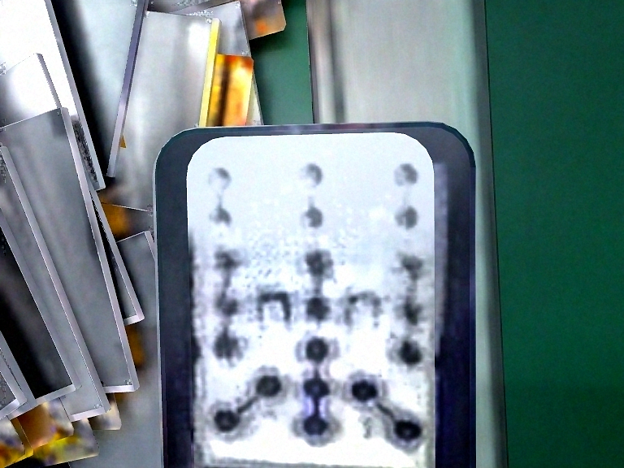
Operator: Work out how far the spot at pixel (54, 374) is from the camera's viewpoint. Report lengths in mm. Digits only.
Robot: 129
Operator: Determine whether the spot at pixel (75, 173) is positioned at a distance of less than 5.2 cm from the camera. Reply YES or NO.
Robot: NO.
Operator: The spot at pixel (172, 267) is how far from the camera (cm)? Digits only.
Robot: 8.0
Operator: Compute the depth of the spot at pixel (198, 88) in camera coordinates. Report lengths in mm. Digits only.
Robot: 131
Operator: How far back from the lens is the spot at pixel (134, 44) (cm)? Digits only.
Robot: 13.2
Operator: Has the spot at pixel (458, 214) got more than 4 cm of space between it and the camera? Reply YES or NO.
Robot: YES.
